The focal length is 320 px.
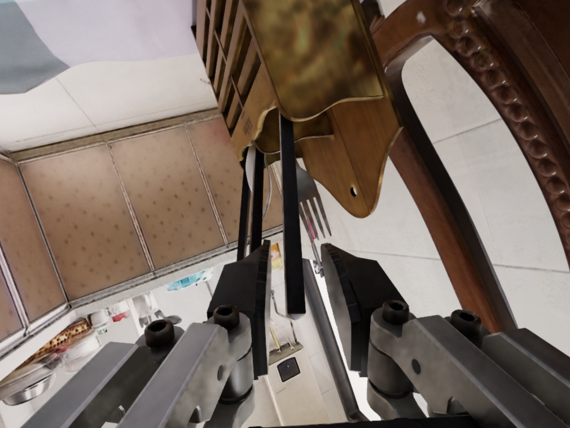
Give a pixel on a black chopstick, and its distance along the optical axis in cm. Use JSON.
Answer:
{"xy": [292, 297], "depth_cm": 11.9}

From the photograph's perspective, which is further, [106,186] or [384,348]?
[106,186]

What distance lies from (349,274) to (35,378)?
5.260 ft

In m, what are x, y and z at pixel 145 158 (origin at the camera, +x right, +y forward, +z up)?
(-0.699, 1.605, 0.280)

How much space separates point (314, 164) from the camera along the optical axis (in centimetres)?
28.9

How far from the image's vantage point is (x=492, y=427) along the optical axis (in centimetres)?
4.0

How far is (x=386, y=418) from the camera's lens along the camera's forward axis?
6.9 cm

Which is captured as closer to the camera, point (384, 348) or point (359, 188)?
point (384, 348)

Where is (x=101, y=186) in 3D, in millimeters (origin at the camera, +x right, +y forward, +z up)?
(-881, 1538, 132)

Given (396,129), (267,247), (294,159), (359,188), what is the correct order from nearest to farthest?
(267,247), (294,159), (396,129), (359,188)

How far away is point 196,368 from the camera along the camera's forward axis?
0.05 meters

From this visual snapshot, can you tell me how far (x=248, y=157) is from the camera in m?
0.26

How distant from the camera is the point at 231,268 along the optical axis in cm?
9.7

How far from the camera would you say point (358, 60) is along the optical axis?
0.17m

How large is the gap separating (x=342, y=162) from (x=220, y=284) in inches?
6.96

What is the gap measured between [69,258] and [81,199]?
0.918 feet

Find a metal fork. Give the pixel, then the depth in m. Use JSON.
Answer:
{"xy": [306, 182], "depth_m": 0.309}

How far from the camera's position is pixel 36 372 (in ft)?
4.03

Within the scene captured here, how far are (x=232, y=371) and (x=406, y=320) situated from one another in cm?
3.8
